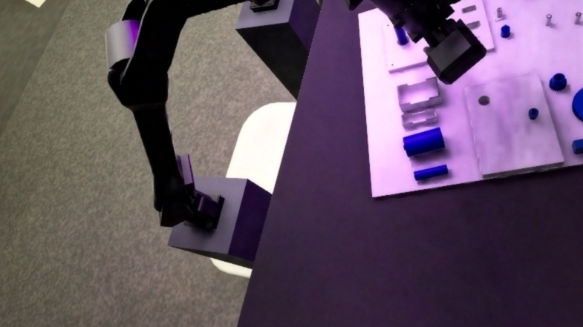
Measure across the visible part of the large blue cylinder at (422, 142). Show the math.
True size: about 5.9 cm
Opposite edges: (404, 148), (443, 137)
Apparent size = sqrt((443 - 404)^2 + (148 - 137)^2) = 41 px
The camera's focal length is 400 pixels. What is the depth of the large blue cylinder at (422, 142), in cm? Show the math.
Depth = focal length * true size / apparent size = 400 * 5.9 / 41 = 57.6 cm
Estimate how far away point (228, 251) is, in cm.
69.8
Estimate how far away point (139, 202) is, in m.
2.001
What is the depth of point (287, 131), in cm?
145.3
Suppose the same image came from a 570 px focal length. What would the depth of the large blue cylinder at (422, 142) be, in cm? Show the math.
Depth = focal length * true size / apparent size = 570 * 5.9 / 41 = 82.0 cm
